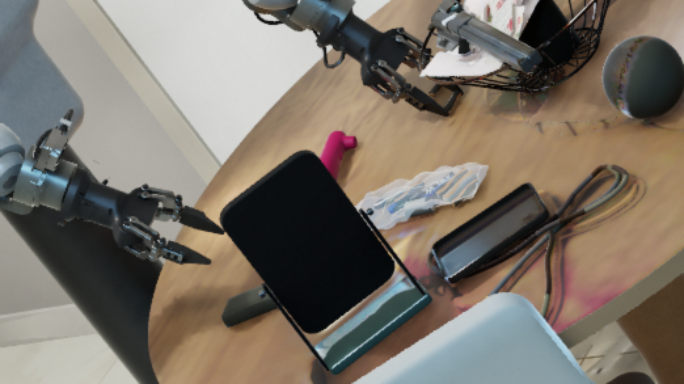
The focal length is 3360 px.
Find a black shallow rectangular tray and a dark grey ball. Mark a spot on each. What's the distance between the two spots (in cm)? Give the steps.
Black shallow rectangular tray: pixel (490, 226), depth ≈ 408.3 cm
Dark grey ball: pixel (640, 92), depth ≈ 403.4 cm
Gap in the image plane ≈ 24.3 cm
Depth gap = 408.3 − 403.4 = 4.9 cm
Straight-line distance = √(gap in the image plane² + depth gap²) = √(24.3² + 4.9²) = 24.8 cm
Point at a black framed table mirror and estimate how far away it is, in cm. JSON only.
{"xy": [333, 245], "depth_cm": 400.8}
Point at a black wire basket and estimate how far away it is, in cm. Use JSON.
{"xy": [608, 0], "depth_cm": 426.4}
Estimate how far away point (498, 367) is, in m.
3.735
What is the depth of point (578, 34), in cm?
438.5
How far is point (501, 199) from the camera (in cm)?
410.2
